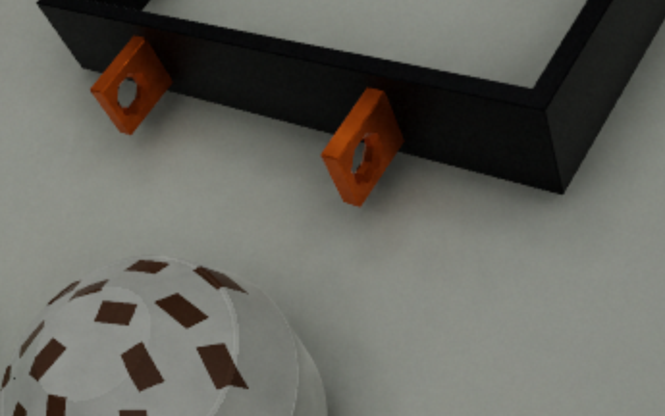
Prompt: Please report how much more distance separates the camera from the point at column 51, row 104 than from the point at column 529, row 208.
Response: 2.4 in.

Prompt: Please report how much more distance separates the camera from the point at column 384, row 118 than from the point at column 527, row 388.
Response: 1.0 in.

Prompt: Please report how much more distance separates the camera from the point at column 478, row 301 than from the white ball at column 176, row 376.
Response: 1.5 in.

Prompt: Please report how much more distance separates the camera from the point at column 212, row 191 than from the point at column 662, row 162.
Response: 1.1 in.

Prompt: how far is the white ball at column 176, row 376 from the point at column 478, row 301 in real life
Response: 2.3 in.

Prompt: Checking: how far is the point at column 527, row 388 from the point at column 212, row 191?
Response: 3.1 in.

